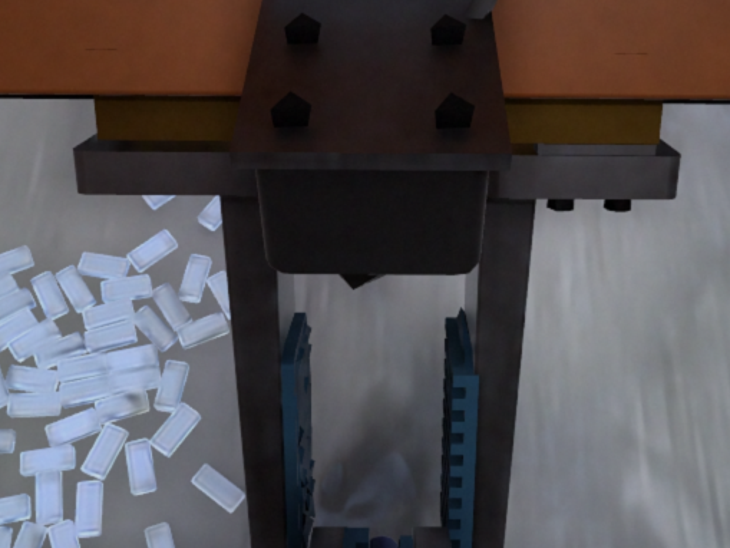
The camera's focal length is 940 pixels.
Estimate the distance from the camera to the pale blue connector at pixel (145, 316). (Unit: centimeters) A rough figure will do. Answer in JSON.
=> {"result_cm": 25}
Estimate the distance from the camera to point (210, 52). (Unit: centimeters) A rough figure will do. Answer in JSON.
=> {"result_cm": 12}
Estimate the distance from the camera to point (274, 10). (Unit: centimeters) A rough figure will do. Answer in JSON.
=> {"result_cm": 11}
